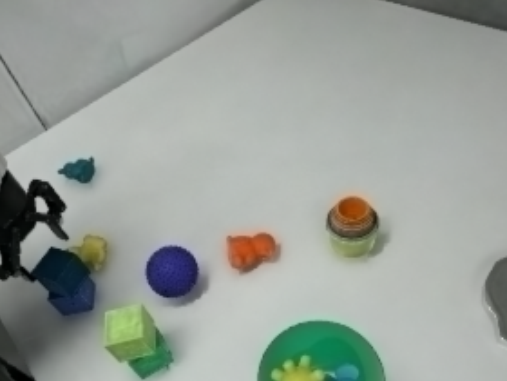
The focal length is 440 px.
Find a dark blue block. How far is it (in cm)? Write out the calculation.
Location: (57, 280)
Edges: (43, 257), (81, 287)
Span in the image = sqrt((81 - 43)^2 + (287 - 257)^2) = 48 px
Physical span: about 7.5 cm
Depth = focal length * physical span / span in the image = 440 * 7.5 / 48 = 68.8 cm
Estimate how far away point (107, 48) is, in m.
1.129
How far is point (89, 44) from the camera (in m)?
1.095
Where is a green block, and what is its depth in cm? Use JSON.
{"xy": [136, 365], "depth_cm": 63.0}
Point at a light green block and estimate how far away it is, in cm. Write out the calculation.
Location: (125, 327)
Edges: (103, 339), (155, 326)
Span in the image = sqrt((155 - 103)^2 + (339 - 326)^2) = 54 px
Physical span: about 7.5 cm
Depth = focal length * physical span / span in the image = 440 * 7.5 / 54 = 61.1 cm
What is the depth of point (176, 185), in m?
0.913
